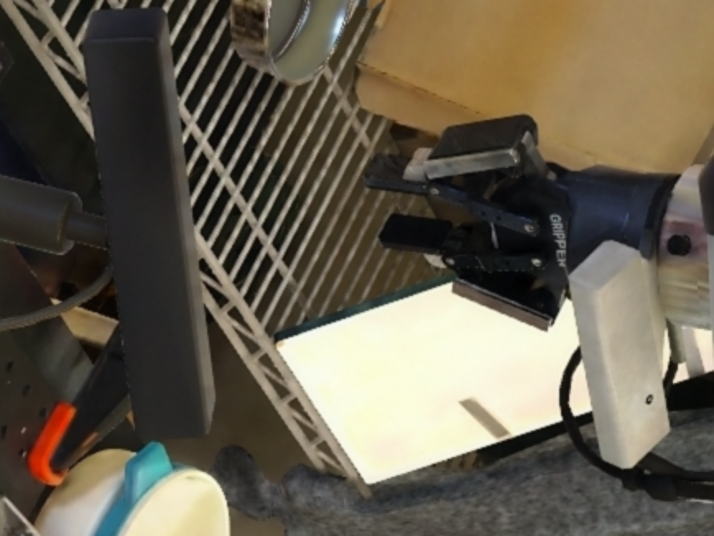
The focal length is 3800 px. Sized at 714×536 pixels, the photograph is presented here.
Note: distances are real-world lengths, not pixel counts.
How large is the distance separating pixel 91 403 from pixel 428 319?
358mm

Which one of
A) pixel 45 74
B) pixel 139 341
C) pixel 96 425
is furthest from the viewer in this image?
pixel 45 74

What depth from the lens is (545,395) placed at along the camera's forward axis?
2392mm

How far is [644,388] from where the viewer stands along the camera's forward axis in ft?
6.603

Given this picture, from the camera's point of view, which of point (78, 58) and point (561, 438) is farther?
point (561, 438)

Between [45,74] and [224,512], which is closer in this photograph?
[224,512]

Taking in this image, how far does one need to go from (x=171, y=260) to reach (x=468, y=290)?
669mm

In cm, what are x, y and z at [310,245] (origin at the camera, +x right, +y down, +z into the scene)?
(-3.8, -1.8, 304.0)

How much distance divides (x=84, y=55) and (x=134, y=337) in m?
0.119

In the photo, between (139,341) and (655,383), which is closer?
(139,341)

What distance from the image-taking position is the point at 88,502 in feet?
6.575

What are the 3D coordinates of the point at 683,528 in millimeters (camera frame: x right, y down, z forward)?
(211, 169, 2461)

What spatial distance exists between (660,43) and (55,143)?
2.005ft

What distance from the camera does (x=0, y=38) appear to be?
2646 millimetres

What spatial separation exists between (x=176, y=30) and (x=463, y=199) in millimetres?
184

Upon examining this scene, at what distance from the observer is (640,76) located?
89.71 inches

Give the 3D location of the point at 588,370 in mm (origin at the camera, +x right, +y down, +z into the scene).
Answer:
(121, 54, 1995)

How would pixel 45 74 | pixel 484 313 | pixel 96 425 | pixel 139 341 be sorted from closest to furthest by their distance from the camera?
pixel 139 341, pixel 96 425, pixel 484 313, pixel 45 74

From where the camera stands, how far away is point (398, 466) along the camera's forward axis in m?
2.429

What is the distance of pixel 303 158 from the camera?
10.115 feet

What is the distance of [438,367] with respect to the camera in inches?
92.04

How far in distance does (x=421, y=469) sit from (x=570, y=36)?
32.3 centimetres

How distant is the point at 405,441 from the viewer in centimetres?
240.4
